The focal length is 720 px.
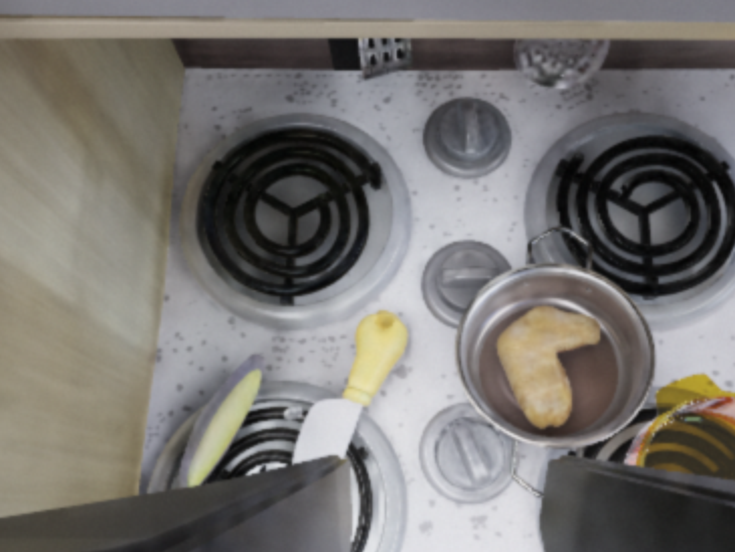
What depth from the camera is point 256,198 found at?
420 mm

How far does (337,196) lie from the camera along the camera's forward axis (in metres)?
0.42

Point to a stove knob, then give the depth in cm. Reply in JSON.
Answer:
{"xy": [474, 444], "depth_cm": 36.2}

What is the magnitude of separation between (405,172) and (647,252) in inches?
5.83

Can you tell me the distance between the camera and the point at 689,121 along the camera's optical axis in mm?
439

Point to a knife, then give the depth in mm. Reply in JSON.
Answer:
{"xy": [329, 432], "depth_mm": 369}

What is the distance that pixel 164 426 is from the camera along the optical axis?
397mm

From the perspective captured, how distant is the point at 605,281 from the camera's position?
0.37 meters

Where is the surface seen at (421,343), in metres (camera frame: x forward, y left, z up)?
(0.403, -0.031, -0.039)

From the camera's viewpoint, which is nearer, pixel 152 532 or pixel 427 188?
pixel 152 532

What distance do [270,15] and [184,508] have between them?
170mm

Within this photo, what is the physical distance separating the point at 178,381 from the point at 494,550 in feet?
0.64

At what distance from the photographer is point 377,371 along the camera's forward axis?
0.38 m

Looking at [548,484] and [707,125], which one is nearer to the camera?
[548,484]

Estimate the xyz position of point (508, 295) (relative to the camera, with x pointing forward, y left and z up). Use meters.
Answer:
(0.394, -0.079, -0.011)

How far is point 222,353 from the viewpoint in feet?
1.34

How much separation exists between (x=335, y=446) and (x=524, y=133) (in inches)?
8.72

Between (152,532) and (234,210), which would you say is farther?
(234,210)

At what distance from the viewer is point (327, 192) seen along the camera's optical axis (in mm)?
425
